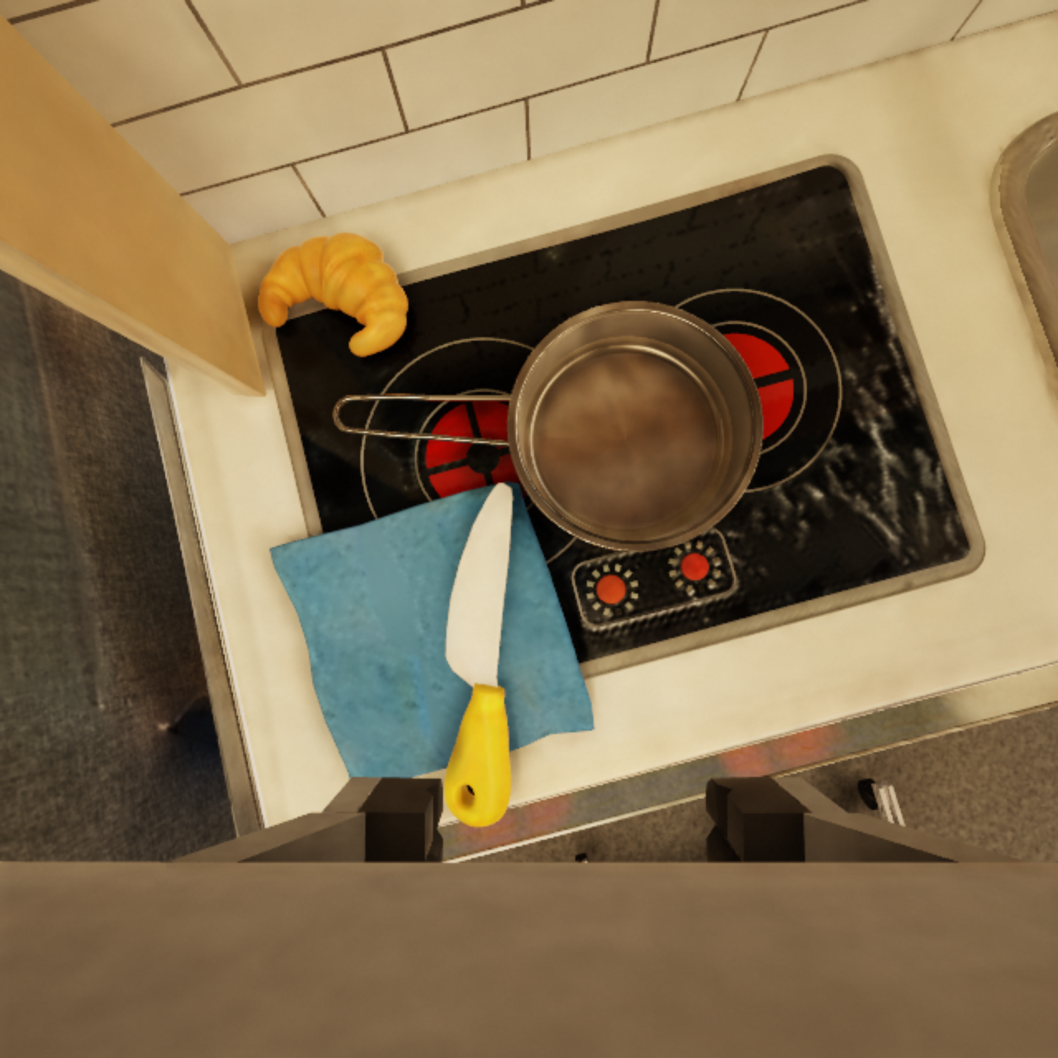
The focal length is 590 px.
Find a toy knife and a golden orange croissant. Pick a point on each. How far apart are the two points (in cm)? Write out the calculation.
Toy knife: pixel (493, 784), depth: about 23.1 cm
Golden orange croissant: pixel (357, 293), depth: about 24.5 cm
Offset in the image plane: about 20.7 cm
Depth offset = 24.5 - 23.1 = 1.4 cm
Straight-line distance = sqrt(offset in the image plane^2 + depth offset^2) = sqrt(20.7^2 + 1.4^2) = 20.7 cm
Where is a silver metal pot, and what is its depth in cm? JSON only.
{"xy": [638, 458], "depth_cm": 25.4}
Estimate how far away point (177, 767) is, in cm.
40.4
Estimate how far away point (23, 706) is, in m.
0.313
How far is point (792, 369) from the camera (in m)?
0.255
